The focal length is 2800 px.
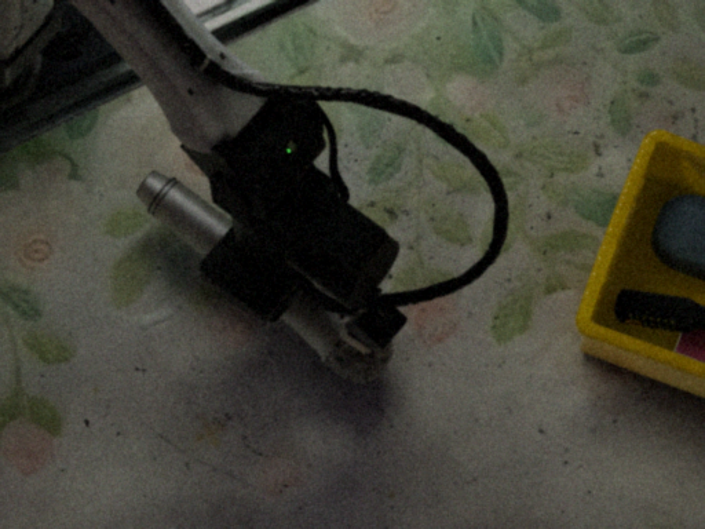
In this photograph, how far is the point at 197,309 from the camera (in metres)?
2.203

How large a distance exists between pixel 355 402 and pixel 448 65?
0.966ft

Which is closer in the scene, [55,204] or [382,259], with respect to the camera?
[382,259]

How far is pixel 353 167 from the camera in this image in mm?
2244

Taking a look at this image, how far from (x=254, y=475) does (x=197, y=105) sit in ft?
1.260

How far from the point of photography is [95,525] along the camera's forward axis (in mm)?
2145

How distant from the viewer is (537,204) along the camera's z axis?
2.237 m

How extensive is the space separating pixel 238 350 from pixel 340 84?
23.9 centimetres

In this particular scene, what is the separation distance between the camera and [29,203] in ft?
7.312

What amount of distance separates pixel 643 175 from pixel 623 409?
0.601 ft

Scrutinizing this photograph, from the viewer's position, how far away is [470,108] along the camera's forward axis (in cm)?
226.2

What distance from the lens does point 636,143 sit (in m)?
2.256

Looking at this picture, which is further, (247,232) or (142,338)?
(142,338)

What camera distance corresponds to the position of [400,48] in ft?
7.473

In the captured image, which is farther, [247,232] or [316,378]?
[316,378]

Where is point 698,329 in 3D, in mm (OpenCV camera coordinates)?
(268, 51, 2170)

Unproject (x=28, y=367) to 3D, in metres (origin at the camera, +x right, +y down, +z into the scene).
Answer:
(-0.253, 0.080, 2.185)
